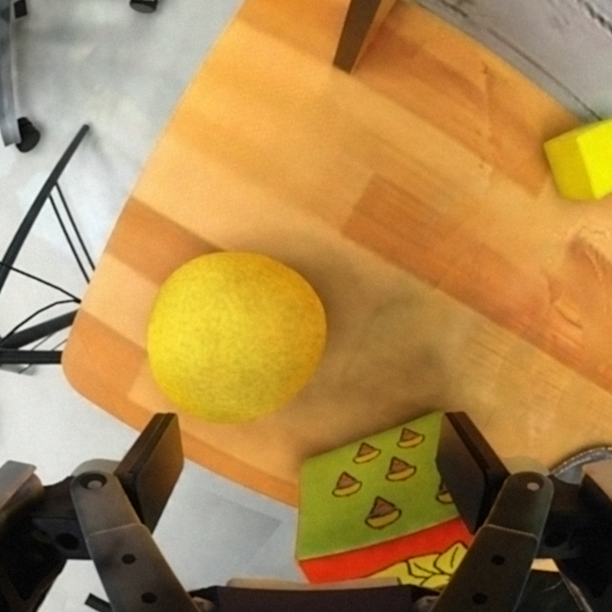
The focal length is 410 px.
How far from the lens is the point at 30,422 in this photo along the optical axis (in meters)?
0.85

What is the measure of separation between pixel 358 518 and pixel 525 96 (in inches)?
7.66

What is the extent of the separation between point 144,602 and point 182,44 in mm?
825

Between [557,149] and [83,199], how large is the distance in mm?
803

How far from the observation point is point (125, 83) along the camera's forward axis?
66.0 cm

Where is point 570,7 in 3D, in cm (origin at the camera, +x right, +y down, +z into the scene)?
(9.3, -9.7, 9.4)

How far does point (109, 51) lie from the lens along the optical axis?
64.0 centimetres

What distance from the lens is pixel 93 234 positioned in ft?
2.41

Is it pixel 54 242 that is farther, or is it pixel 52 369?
pixel 52 369

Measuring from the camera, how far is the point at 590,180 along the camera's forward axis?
140mm

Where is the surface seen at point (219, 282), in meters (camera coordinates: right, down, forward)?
(-0.027, -0.007, 0.126)

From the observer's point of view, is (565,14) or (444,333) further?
(444,333)

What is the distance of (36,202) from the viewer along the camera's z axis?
0.51 m

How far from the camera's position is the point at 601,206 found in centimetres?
17.1

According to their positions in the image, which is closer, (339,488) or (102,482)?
(102,482)

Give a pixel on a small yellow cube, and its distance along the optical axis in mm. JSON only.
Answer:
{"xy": [581, 169], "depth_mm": 142}

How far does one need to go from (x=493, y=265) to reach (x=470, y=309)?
0.02 meters

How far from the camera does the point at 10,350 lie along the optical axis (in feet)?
1.30
